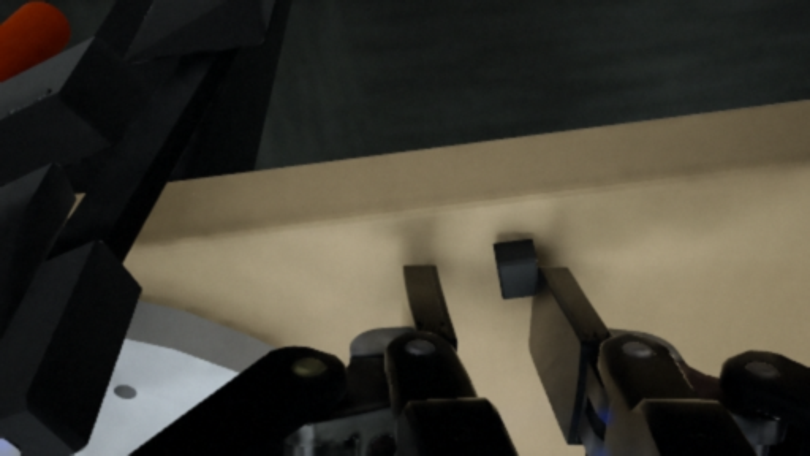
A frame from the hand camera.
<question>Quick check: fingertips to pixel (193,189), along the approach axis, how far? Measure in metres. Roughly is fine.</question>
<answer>around 0.02 m</answer>
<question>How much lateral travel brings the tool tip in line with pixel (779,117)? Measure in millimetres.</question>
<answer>right by 67 mm</answer>
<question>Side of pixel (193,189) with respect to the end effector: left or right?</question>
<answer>left</answer>
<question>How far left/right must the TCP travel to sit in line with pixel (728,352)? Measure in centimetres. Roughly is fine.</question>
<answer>right by 7 cm</answer>
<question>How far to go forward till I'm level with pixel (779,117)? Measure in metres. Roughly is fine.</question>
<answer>around 0.01 m</answer>
